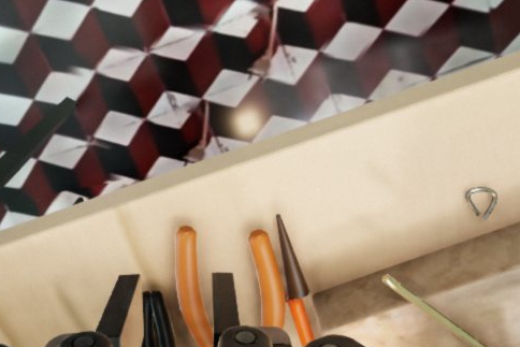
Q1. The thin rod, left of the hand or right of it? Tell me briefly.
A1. Right for the thin rod.

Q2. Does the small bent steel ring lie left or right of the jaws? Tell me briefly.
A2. My answer: right.

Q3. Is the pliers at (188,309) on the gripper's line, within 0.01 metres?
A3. no

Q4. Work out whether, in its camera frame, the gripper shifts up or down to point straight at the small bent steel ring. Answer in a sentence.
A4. Shift up, then it points at the small bent steel ring.

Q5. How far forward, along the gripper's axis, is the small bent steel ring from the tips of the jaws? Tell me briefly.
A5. About 0.051 metres.

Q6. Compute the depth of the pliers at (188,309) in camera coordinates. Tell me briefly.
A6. Around 0.219 metres.

